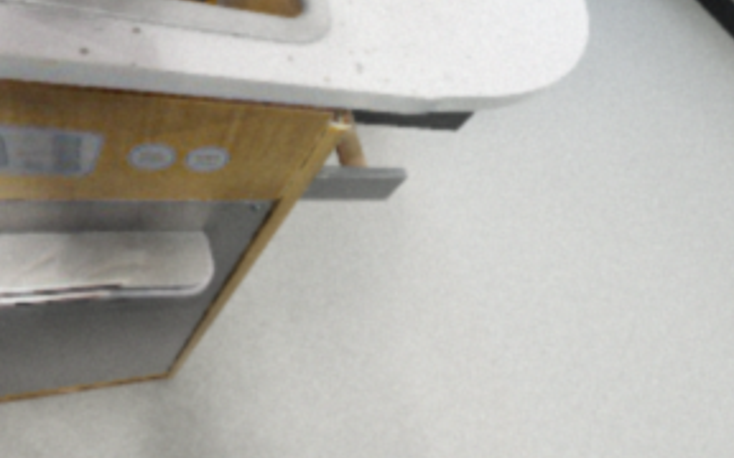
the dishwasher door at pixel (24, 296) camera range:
8.6 inches.
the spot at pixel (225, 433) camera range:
23.9 inches.
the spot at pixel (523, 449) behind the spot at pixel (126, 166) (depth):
23.9 inches.
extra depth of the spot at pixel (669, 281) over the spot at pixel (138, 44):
42.2 inches.
